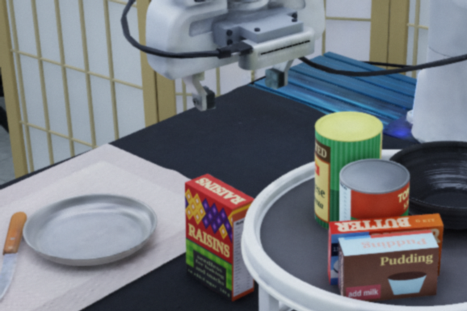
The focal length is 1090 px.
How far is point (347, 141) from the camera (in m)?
1.005
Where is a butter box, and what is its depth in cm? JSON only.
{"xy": [394, 222], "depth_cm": 96.5}
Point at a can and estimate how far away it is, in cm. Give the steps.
Position in the image: (389, 195)
Edges: (339, 189), (408, 189)
Span in the image = 408 - 339 = 69 px
Actual span ~ 6.2 cm
Depth = focal length * actual span / span in the image = 1090 * 6.2 / 69 = 97.9 cm
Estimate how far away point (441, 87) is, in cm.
155.9
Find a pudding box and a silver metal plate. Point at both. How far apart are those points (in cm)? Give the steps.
Pudding box: at (378, 270), depth ~ 93.6 cm
Silver metal plate: at (86, 241), depth ~ 136.3 cm
Gap across the image ~ 33.8 cm
Depth gap = 136.3 - 93.6 = 42.7 cm
Total distance = sqrt(gap across the image**2 + depth gap**2) = sqrt(33.8**2 + 42.7**2) = 54.5 cm
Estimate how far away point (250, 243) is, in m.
1.017
